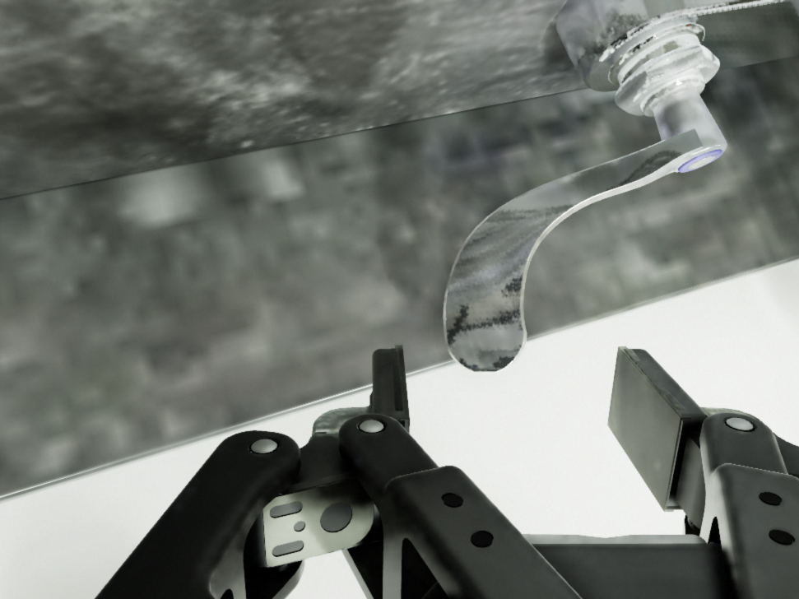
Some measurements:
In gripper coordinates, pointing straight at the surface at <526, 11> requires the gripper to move up.
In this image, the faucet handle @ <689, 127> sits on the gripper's right.
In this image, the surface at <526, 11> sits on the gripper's right.
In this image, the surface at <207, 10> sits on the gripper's left.
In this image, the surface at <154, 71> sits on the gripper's left.
